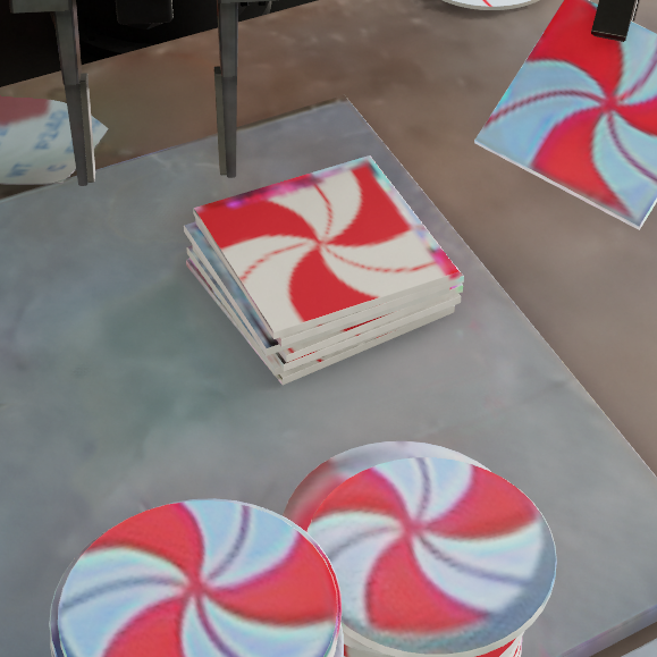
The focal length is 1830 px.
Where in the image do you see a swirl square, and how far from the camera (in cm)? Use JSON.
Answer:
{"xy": [587, 102], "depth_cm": 97.4}

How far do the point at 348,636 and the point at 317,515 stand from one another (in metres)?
0.053

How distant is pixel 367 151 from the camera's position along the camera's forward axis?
1.019m

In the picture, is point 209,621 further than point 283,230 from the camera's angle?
No

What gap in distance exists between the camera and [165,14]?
2.575ft

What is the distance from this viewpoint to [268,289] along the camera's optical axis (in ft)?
2.910

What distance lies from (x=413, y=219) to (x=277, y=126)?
0.144 meters

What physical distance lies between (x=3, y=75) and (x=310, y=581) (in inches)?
37.59

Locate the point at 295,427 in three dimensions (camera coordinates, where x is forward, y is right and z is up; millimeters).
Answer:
(870, -16, -47)

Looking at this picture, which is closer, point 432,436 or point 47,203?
point 432,436

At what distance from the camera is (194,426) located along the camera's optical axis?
0.870 metres

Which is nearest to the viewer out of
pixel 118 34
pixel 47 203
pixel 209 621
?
pixel 209 621

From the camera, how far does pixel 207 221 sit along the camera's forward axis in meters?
0.923

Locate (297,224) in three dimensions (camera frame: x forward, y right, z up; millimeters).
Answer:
(922, -15, 53)

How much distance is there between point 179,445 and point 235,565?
0.207m

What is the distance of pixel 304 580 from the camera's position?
655mm

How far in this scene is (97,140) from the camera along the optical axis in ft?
3.424

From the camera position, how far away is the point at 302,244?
91.1 centimetres
